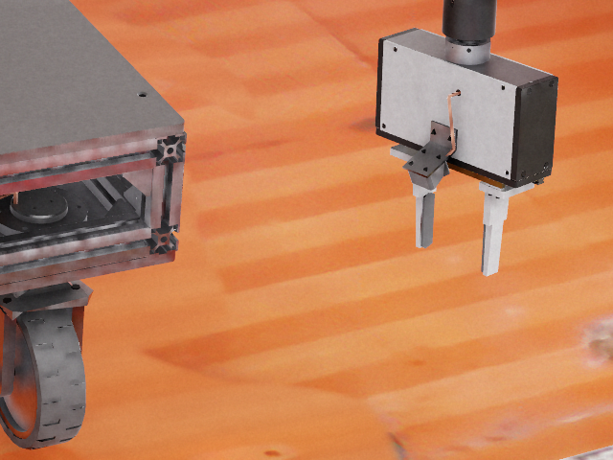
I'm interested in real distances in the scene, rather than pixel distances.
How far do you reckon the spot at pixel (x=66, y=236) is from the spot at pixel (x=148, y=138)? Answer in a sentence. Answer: Between the spot at pixel (x=66, y=236) and the spot at pixel (x=148, y=138), the distance is 0.11 meters.
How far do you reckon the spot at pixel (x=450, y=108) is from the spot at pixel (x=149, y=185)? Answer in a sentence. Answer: Between the spot at pixel (x=450, y=108) and the spot at pixel (x=149, y=185), the distance is 0.34 meters.
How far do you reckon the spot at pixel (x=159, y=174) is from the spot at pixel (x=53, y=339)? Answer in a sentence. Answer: Between the spot at pixel (x=159, y=174) and the spot at pixel (x=53, y=339), the distance is 0.20 meters.
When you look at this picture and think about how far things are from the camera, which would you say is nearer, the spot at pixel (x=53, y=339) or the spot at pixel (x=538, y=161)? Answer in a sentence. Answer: Of the spot at pixel (x=53, y=339) and the spot at pixel (x=538, y=161), the one in front from the camera's view is the spot at pixel (x=538, y=161).
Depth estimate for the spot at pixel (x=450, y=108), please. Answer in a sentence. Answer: From the lens, the spot at pixel (x=450, y=108) is about 2.11 meters away.
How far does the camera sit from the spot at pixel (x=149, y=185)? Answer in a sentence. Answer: The estimated depth of the spot at pixel (x=149, y=185) from the camera is 2.34 meters.
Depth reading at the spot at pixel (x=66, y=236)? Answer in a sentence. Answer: The camera sees the spot at pixel (x=66, y=236) at a depth of 2.33 meters.
